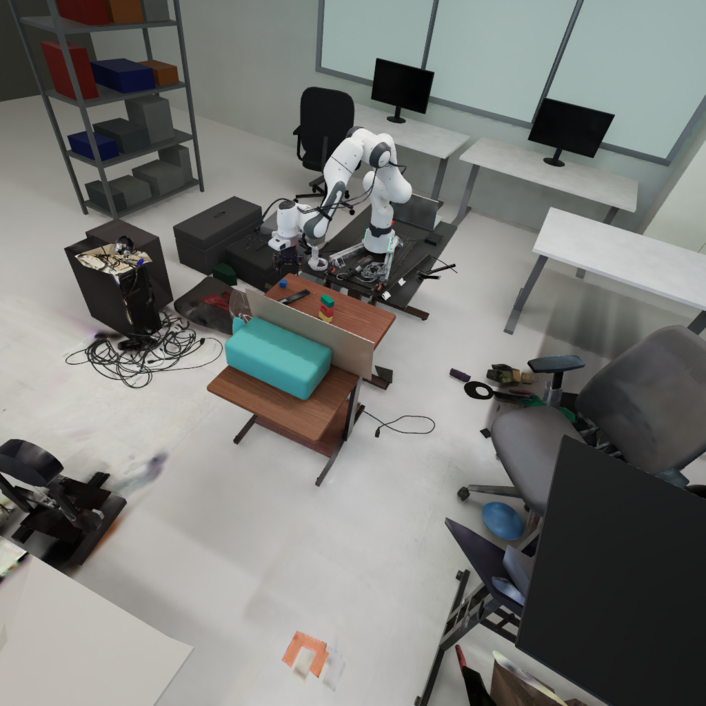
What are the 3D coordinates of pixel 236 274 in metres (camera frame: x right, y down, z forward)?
(-0.904, -0.609, 3.252)

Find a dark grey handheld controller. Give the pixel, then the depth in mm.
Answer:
[364, 266], 2209 mm

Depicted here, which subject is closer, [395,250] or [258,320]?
[258,320]

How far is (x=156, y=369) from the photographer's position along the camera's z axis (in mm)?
2515

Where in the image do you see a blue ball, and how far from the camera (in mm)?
(500,525), 1974 mm

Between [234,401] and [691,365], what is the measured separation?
5.750 ft

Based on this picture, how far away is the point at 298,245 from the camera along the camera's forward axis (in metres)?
3.412

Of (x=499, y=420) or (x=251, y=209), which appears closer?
(x=499, y=420)

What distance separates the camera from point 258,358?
5.563ft

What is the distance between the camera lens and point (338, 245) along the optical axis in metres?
2.400

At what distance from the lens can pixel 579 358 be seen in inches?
72.28

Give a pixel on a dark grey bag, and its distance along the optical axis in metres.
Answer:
(215, 291), 2.893 metres

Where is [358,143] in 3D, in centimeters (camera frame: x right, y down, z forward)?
(2.4, -84.2, 168.1)

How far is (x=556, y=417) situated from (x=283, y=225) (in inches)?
58.26

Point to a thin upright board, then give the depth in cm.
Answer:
(348, 358), 179.2 cm

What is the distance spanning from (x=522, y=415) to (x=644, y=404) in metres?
0.465

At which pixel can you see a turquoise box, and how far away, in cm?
(272, 347), 174.6 cm

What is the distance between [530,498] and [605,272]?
1.648 metres

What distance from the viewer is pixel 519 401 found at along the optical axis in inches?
105.33

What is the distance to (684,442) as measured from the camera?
152.3 cm

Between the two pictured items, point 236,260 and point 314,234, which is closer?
point 314,234

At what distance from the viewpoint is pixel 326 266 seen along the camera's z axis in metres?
2.202
